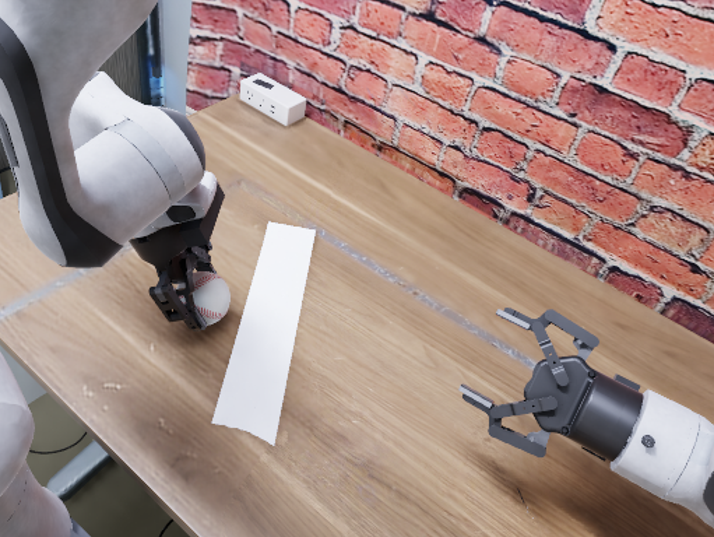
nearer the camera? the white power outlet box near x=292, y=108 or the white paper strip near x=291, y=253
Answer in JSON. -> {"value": "white paper strip"}
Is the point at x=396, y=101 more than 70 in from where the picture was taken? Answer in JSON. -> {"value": false}
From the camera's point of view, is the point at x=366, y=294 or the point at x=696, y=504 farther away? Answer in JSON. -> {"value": "point at x=366, y=294"}
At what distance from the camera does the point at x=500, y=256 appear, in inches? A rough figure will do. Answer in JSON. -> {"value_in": 41}
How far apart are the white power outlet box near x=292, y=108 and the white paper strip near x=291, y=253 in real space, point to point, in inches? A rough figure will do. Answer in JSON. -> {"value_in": 15}
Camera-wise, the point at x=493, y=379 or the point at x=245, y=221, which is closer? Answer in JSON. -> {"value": "point at x=493, y=379"}
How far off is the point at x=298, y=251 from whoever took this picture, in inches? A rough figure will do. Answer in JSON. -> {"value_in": 37}
